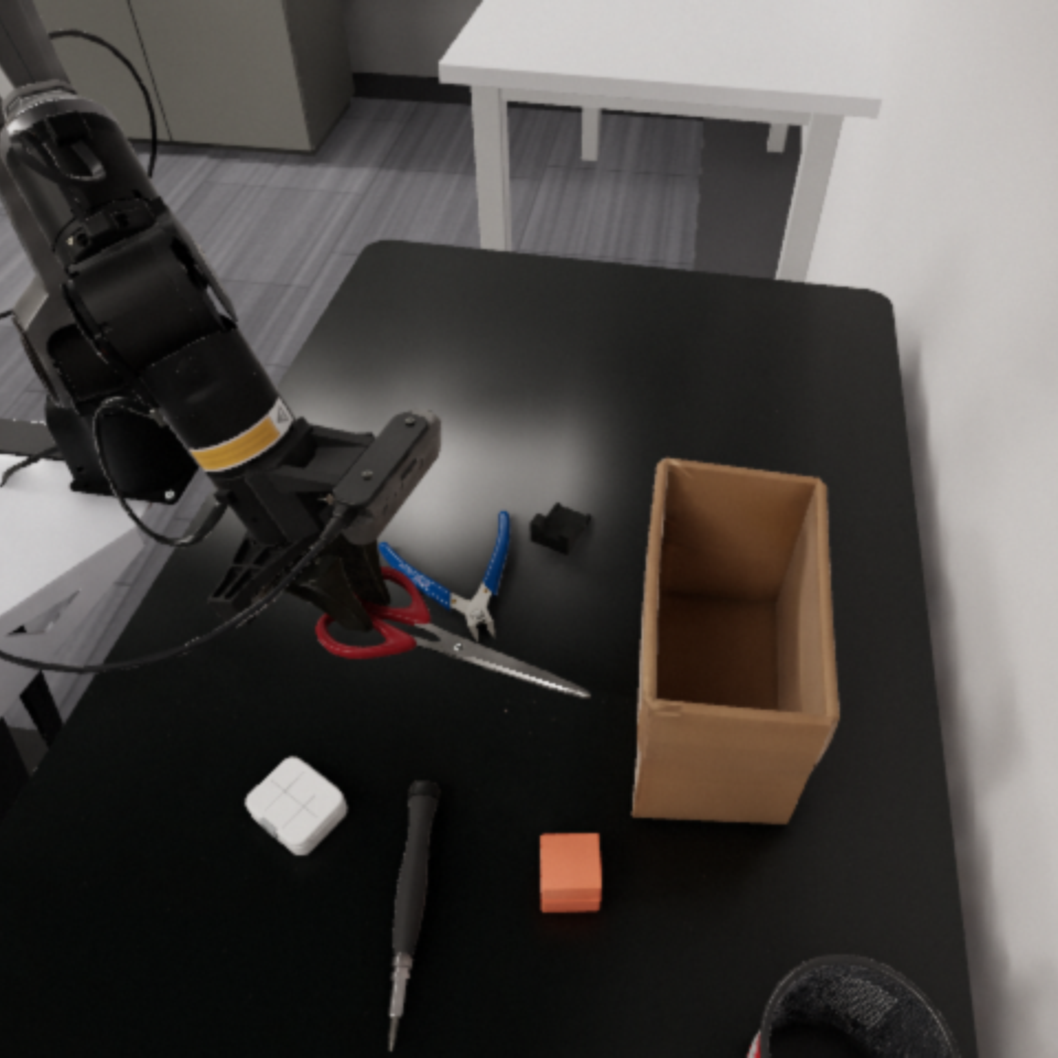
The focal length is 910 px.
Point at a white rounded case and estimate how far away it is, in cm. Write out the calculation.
Pixel: (292, 821)
Endpoints: (267, 776), (327, 835)
Apparent span = √((327 − 267)² + (835 − 776)²) = 84 px
Real span ≈ 5.5 cm
Distance from the camera = focal length × real span ÷ apparent span = 910 × 5.5 ÷ 84 = 59.6 cm
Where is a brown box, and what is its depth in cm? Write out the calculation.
Pixel: (739, 679)
Endpoints: (733, 821), (750, 469)
Apparent span = √((750 − 733)² + (821 − 469)²) = 352 px
Real span ≈ 22.9 cm
Distance from the camera = focal length × real span ÷ apparent span = 910 × 22.9 ÷ 352 = 59.2 cm
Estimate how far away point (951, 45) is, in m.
1.014
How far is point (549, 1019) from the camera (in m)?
0.506
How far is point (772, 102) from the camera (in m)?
1.404
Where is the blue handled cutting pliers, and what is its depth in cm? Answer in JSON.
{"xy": [446, 598], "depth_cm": 69.5}
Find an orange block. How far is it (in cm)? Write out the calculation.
Pixel: (567, 884)
Endpoints: (570, 833), (570, 911)
Apparent span = 911 − 833 = 78 px
Real span ≈ 4.6 cm
Distance from the camera = focal length × real span ÷ apparent span = 910 × 4.6 ÷ 78 = 53.7 cm
